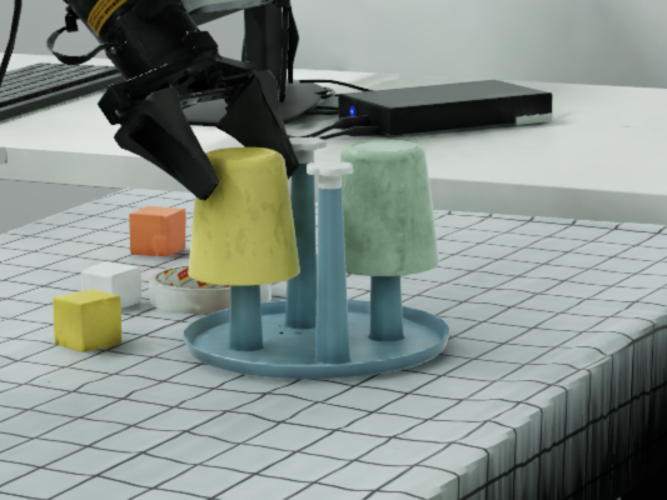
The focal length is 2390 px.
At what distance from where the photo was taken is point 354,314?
1721mm

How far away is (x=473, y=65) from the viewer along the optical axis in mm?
3046

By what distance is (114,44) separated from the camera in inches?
63.83

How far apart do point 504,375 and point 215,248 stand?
0.686ft

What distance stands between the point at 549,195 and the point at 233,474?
0.814 meters

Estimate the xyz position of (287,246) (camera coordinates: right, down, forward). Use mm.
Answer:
(-31, -2, 1600)

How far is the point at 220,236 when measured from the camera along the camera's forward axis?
1.586 m

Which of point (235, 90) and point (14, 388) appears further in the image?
point (235, 90)

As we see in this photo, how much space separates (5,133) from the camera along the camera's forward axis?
2.433 metres

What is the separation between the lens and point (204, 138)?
238.9cm

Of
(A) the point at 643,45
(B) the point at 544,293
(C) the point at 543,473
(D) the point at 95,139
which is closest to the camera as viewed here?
(C) the point at 543,473

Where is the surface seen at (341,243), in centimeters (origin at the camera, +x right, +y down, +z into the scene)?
(0.5, -0.5, 157.7)

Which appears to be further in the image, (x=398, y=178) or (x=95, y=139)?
(x=95, y=139)

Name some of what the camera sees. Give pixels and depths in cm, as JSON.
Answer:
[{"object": "orange block", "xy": [159, 228], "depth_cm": 192.1}, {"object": "blue cup stand", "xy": [338, 343], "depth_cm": 158.5}, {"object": "yellow block", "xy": [76, 324], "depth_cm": 163.6}, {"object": "black case", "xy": [434, 103], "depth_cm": 239.2}, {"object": "yellow cup", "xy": [263, 236], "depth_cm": 158.7}]

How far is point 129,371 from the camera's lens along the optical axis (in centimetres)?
158.6

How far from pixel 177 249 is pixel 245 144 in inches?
11.72

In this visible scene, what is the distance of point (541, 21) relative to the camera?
9.830 feet

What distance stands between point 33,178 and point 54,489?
3.392ft
